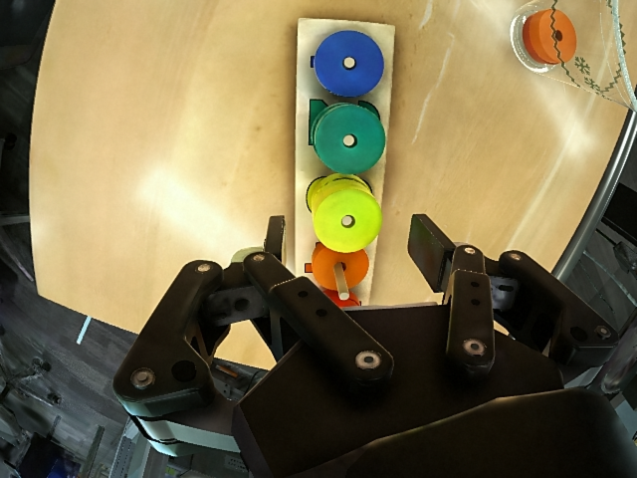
**Question:** So how far away from us is the green disc at (341, 153) in this picture? (Unit: mm) Just the number.
**Answer:** 166

**Question:** What is the depth value of the yellow disc at (362, 213)? (Unit: mm) Just the number.
**Answer:** 171

**Question:** Estimate depth: the yellow cylinder at (340, 176). (Unit: mm) Just the number.
**Answer:** 184

**Question:** Can you tell how far the blue cylinder at (364, 49) is from the camera? (Unit: mm) Just the number.
**Answer:** 151

**Question:** How distant is the green disc at (341, 153) from pixel (154, 48)? (Unit: mm) Just the number.
**Answer:** 131

